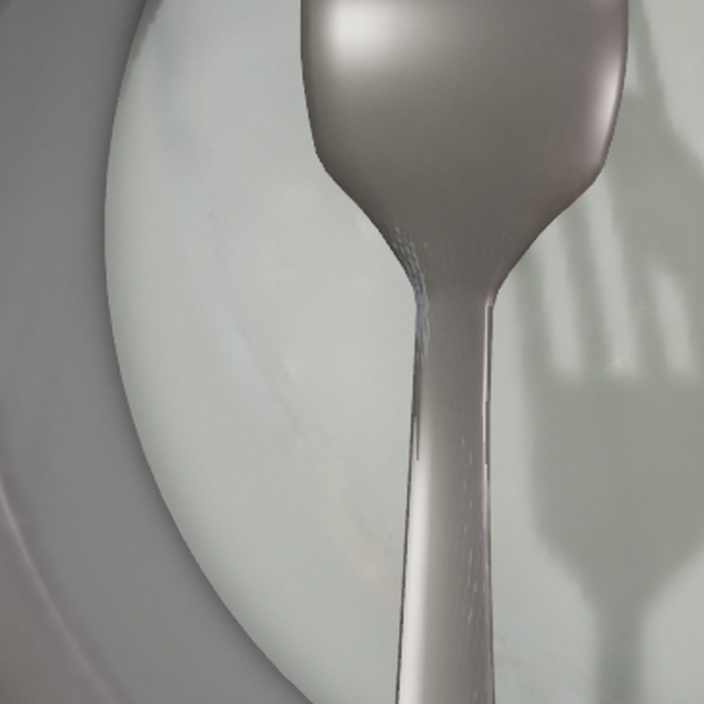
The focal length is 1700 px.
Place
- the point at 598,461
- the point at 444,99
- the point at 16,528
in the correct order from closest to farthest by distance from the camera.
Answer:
1. the point at 444,99
2. the point at 16,528
3. the point at 598,461

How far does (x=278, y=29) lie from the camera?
0.633 ft

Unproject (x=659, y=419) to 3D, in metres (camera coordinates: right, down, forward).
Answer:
(0.035, 0.008, 0.190)

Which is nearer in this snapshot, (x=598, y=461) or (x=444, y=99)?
(x=444, y=99)

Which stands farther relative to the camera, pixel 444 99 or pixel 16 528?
pixel 16 528

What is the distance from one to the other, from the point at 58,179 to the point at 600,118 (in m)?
0.083

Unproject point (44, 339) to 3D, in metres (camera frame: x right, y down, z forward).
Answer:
(-0.032, -0.001, 0.180)

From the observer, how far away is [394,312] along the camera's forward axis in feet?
0.630

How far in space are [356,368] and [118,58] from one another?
0.142ft

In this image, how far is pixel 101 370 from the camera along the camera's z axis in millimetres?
190

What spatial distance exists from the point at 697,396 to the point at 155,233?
2.51 inches

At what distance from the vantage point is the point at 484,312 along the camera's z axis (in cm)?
11.7

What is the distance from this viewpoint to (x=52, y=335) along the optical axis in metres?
0.181

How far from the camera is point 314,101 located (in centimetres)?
11.6

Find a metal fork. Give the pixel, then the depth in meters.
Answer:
[516,101], 0.115 meters

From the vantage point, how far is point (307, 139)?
193 mm

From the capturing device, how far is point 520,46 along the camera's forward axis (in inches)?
4.55
